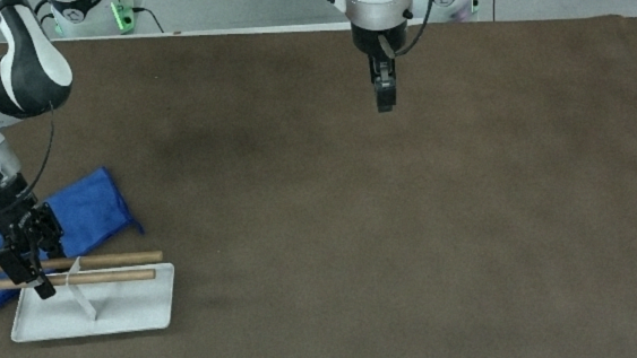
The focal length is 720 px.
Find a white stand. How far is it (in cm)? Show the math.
Pixel: (121, 307)
Endpoints: (18, 302), (172, 287)
Size in the image = sqrt((172 - 18)^2 + (302 - 287)^2) = 155 px
Actual size ≈ 24.4 cm
Depth = focal length * actual size / size in the image = 720 * 24.4 / 155 = 113.3 cm
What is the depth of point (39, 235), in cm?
103.0
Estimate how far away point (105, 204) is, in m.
1.276
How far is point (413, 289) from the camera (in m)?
1.146
